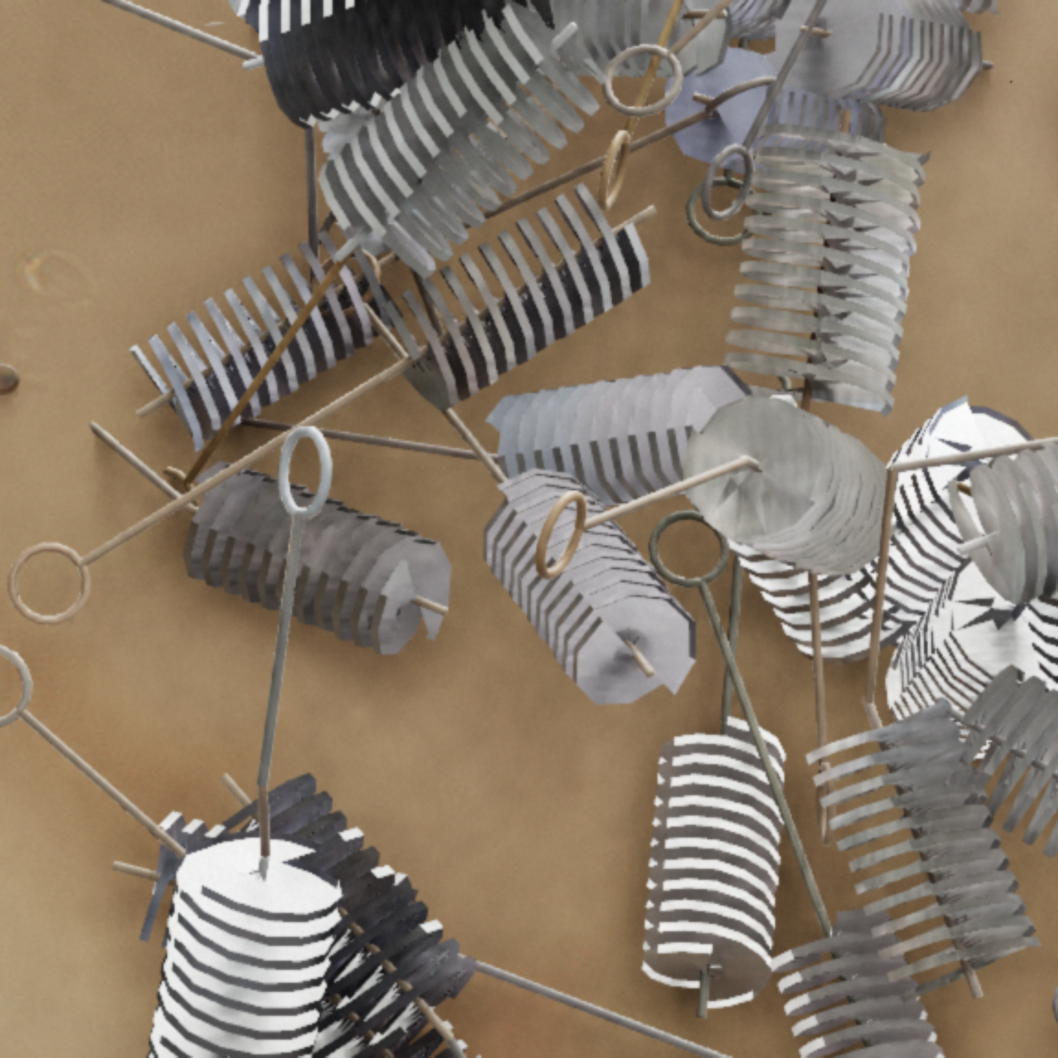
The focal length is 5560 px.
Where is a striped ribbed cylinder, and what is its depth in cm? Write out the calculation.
Pixel: (706, 886)
Edge pixels: (652, 839), (778, 847)
Apparent size = sqrt((778 - 652)^2 + (847 - 839)^2) = 126 px
Actual size ≈ 1.9 cm
Distance from the camera = focal length * actual size / apparent size = 5560 * 1.9 / 126 = 83.8 cm
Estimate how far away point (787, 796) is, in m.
0.849
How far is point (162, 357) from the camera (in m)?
0.855
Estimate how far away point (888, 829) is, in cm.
80.0
